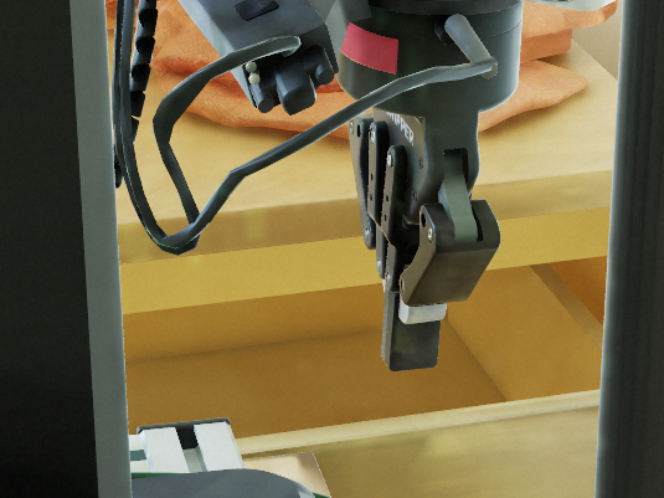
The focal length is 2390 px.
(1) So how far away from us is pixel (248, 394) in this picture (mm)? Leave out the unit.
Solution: 1470
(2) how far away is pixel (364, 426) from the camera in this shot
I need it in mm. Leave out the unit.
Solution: 1081
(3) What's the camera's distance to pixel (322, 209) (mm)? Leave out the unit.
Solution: 1197
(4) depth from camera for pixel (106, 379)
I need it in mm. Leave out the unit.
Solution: 538
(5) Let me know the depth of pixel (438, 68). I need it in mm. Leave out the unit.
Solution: 839
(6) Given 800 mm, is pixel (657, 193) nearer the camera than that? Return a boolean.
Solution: true
